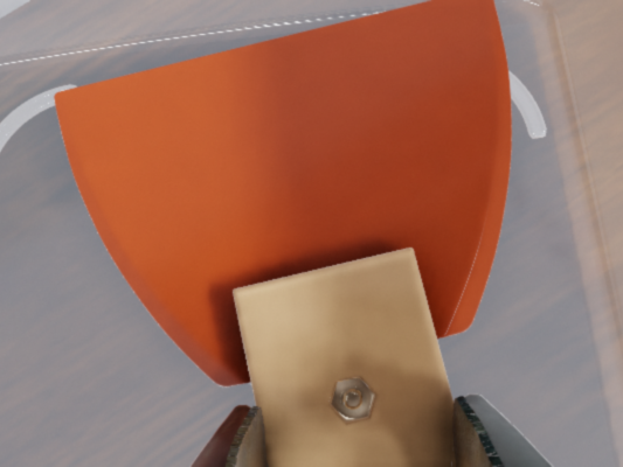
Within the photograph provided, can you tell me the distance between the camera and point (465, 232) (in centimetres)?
10.8

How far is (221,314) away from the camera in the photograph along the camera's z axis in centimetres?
10.8

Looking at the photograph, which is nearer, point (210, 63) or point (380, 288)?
point (380, 288)

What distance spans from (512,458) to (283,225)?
0.193ft

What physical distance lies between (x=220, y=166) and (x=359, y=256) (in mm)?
34

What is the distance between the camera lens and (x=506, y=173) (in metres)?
0.112

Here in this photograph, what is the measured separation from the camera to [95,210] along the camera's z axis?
0.116m

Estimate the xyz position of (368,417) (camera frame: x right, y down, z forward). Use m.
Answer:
(0.010, 0.032, 0.097)

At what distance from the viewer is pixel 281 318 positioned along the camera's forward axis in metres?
0.100

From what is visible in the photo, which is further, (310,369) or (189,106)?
(189,106)

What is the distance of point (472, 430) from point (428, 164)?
2.07 inches

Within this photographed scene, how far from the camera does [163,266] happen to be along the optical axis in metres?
0.111

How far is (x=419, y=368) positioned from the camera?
9.7 cm

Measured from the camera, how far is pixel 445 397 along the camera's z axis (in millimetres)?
96

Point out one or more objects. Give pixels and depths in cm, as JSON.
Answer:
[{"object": "orange scraper", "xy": [338, 305], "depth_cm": 10.0}]

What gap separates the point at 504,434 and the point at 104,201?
0.284 feet

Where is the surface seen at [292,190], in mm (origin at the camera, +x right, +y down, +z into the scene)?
(-4, -9, 113)
